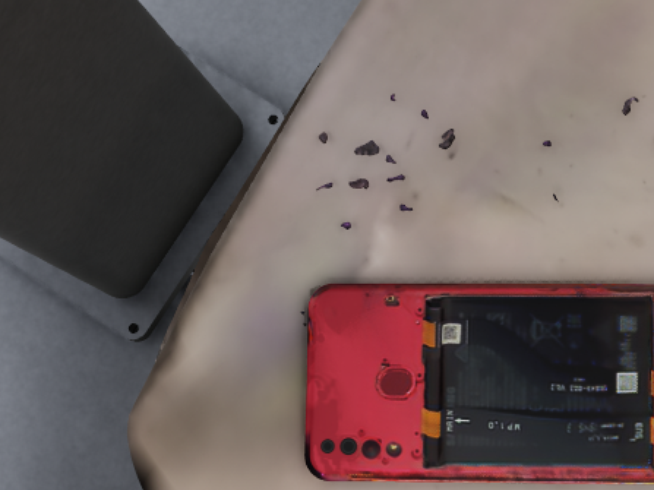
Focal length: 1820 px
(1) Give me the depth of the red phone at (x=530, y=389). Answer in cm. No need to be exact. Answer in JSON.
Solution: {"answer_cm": 73}
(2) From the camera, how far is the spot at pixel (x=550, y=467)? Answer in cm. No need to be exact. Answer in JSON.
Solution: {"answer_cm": 72}
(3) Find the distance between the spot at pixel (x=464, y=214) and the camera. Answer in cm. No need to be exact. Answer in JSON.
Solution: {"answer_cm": 76}
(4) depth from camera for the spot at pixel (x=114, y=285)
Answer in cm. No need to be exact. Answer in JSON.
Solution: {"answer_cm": 112}
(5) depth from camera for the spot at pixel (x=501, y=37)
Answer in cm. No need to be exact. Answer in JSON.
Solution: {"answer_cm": 77}
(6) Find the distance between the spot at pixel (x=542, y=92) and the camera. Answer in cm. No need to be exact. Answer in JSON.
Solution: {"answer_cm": 76}
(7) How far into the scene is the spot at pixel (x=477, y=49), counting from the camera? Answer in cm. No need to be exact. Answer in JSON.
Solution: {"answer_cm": 77}
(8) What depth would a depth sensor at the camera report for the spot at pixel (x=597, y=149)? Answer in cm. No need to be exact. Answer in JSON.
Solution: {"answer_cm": 75}
